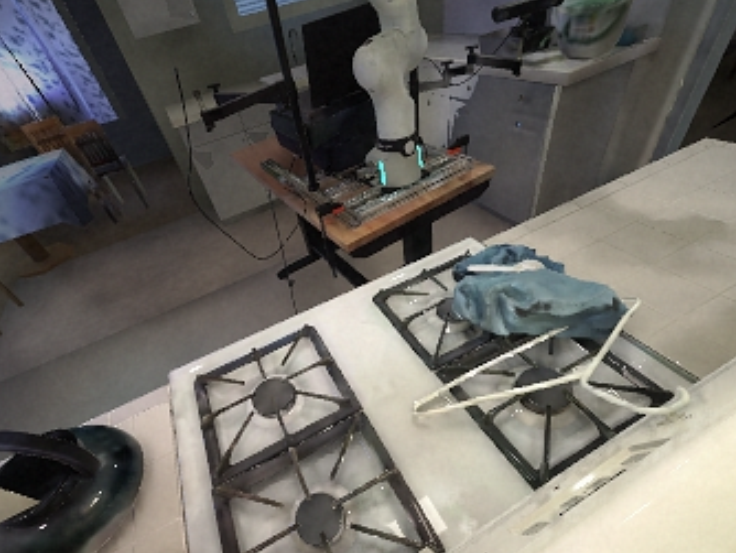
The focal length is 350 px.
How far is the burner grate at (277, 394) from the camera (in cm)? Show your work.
Real size ≈ 25.9 cm
Edge pixels: (202, 432), (336, 365)
Size in pixels = √((336 - 202)² + (432 - 365)²) = 150 px
Depth = focal length × real size / size in pixels = 350 × 25.9 / 150 = 60.4 cm
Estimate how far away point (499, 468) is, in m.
0.49
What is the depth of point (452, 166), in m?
1.17
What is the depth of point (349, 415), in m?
0.58
